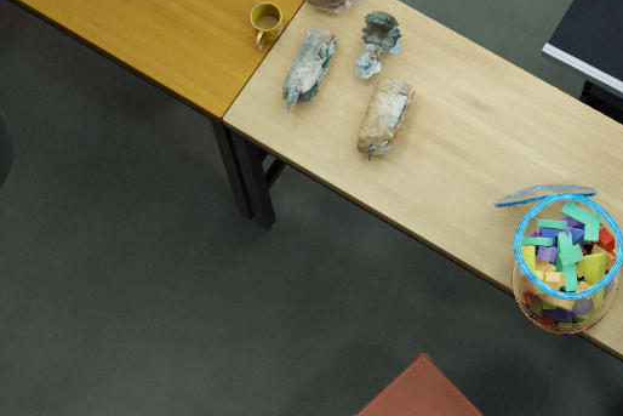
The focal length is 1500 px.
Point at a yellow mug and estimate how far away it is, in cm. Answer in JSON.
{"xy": [266, 26], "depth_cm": 447.0}
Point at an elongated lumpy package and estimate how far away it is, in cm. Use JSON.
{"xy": [303, 62], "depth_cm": 435.0}
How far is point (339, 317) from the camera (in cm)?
519.8
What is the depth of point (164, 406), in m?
5.095
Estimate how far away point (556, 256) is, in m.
4.024
